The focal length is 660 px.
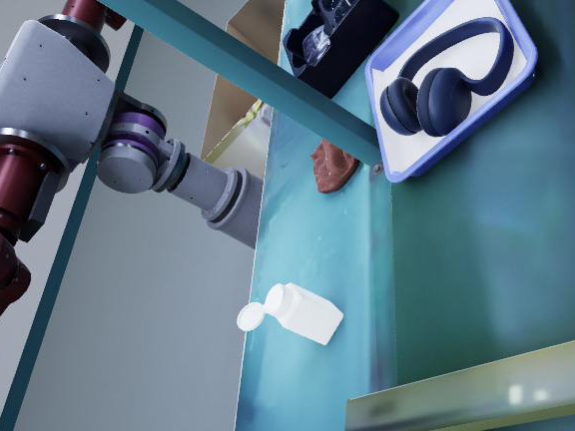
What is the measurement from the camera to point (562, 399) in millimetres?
578

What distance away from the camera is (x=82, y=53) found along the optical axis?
4.434 ft

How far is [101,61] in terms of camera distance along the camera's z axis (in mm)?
1435

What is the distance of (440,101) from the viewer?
851 mm

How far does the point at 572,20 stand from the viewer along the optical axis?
81.8 cm

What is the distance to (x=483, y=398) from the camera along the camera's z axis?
0.643 meters

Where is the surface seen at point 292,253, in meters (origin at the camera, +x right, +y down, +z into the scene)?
(0.009, 0.066, 1.126)

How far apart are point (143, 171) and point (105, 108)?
146mm

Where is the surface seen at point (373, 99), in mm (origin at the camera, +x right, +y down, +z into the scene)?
(139, -188, 1060)

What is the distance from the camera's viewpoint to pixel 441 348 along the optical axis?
0.757m

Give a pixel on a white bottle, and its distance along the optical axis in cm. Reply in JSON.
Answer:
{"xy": [297, 317], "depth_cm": 90.5}

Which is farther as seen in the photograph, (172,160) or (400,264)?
(172,160)

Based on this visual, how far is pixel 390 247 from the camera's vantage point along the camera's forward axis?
918mm

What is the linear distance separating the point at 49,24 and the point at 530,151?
3.382 feet

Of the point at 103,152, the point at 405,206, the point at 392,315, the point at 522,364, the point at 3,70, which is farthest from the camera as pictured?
the point at 103,152

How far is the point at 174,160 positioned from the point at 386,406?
2.679 ft

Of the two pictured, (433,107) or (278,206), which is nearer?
(433,107)

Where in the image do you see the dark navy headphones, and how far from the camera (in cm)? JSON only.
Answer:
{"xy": [444, 99], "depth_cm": 85.1}

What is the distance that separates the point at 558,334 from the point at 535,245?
4.29 inches
